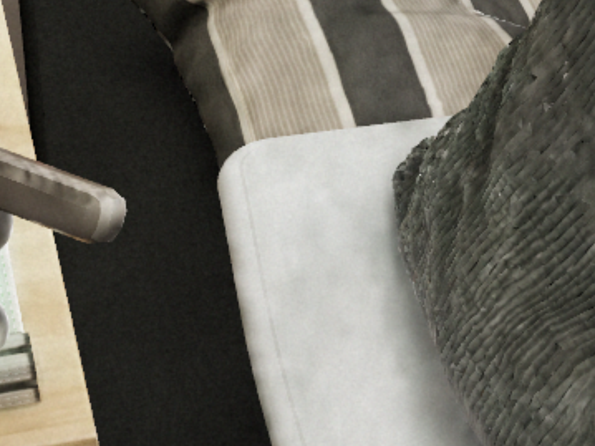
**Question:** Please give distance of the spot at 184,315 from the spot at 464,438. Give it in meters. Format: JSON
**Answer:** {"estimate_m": 0.43}

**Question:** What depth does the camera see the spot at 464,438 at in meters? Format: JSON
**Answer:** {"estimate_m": 2.56}

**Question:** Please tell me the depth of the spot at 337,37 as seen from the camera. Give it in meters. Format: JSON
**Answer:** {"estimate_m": 2.96}

